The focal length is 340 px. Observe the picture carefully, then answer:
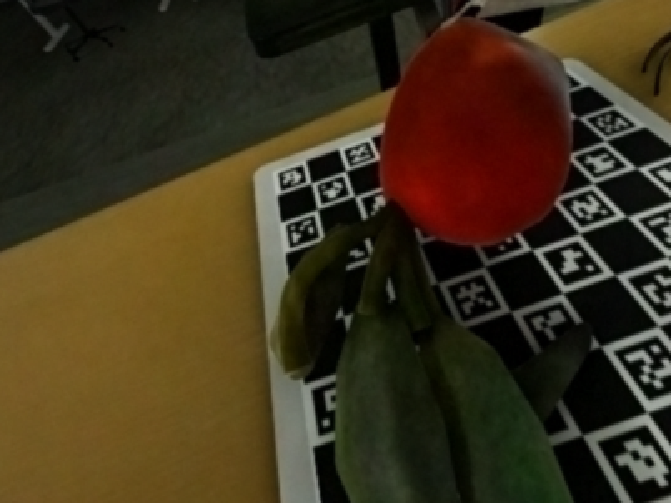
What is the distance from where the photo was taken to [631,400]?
0.10 metres

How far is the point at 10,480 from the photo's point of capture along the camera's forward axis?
0.15 metres

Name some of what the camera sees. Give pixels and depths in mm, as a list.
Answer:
- radish [408, 438]: 90 mm

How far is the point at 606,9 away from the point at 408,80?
0.23 meters

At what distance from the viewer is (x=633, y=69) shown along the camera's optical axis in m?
0.17

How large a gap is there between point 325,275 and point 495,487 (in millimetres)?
69

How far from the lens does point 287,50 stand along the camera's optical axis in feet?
0.97

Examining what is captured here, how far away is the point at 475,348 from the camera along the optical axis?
100 mm

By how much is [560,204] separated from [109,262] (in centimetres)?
23.5

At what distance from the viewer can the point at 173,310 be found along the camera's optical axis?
176 millimetres

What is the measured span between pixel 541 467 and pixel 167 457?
0.416 ft

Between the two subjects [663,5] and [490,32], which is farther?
[663,5]

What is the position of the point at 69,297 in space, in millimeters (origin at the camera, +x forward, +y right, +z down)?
(202, -140, 23)

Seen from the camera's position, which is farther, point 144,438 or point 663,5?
point 663,5

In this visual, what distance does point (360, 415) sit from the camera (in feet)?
0.32

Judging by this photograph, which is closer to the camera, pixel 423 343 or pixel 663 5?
pixel 423 343

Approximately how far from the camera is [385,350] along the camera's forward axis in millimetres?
102

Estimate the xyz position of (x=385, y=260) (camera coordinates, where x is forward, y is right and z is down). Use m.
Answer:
(0.108, 0.017, 0.002)
